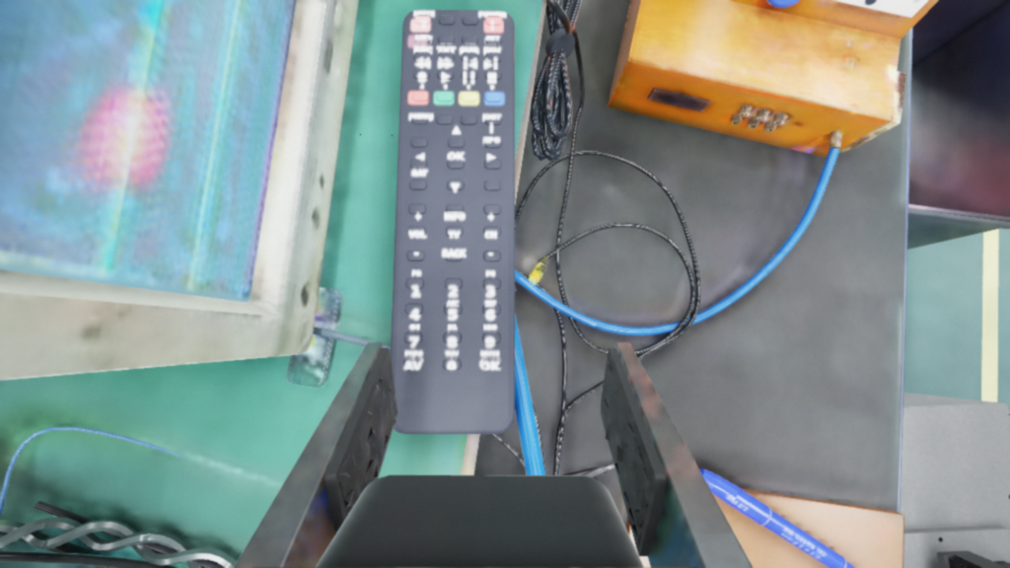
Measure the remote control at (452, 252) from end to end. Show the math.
Real span: about 17.3 cm
Endpoints: (452, 10), (452, 433)
Span in the image = 433 - 10 = 423 px
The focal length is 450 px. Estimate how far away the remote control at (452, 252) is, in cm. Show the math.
Distance from the camera = focal length * real span / span in the image = 450 * 17.3 / 423 = 18.4 cm
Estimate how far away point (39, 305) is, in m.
0.072
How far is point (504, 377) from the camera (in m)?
0.172
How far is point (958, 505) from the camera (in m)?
0.715
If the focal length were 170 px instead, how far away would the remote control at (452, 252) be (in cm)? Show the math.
Distance from the camera = focal length * real span / span in the image = 170 * 17.3 / 423 = 7.0 cm
